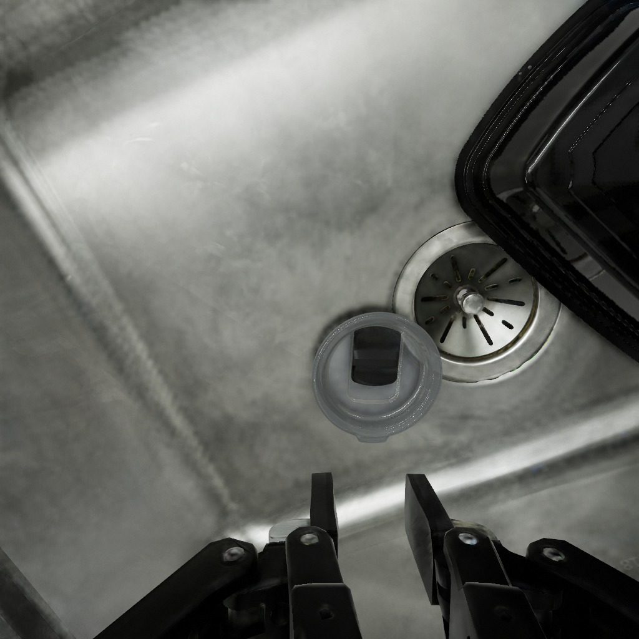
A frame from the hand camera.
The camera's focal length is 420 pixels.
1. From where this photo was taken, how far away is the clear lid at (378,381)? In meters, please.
0.292 m
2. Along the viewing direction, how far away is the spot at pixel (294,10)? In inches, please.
9.2 in
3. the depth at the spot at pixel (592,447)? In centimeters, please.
29.7 cm
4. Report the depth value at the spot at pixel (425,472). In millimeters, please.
319 mm
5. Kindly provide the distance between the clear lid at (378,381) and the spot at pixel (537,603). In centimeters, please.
19.8 cm
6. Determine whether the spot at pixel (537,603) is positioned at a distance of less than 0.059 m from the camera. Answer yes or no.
no
